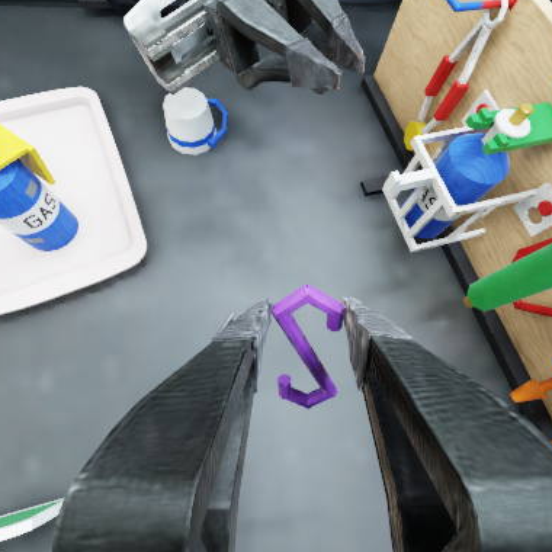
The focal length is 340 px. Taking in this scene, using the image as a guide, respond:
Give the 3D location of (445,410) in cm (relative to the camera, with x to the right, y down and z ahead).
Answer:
(3.3, 2.6, 6.7)

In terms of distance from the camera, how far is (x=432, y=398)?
0.070 meters

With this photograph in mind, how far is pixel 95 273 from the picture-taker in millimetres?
294

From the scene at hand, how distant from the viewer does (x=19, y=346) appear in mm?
285

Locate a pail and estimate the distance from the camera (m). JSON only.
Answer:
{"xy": [199, 137], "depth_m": 0.337}

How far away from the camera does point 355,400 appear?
0.944ft

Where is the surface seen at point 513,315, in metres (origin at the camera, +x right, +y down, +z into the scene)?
(0.207, 0.033, 0.290)

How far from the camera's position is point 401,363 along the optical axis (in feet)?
0.268

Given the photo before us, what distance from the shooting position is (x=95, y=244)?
314mm

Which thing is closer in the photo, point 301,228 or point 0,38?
point 301,228

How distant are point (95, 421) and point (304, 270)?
0.208m

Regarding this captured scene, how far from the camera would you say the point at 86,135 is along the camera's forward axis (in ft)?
1.154

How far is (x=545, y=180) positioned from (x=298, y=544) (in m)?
0.312

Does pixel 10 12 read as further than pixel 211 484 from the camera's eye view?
Yes

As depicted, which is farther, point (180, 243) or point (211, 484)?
point (180, 243)

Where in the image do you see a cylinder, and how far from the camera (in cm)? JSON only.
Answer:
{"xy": [48, 224], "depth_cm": 27.8}

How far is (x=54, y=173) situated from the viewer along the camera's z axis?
333mm

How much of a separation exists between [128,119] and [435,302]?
14.75 inches

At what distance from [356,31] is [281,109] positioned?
187 millimetres
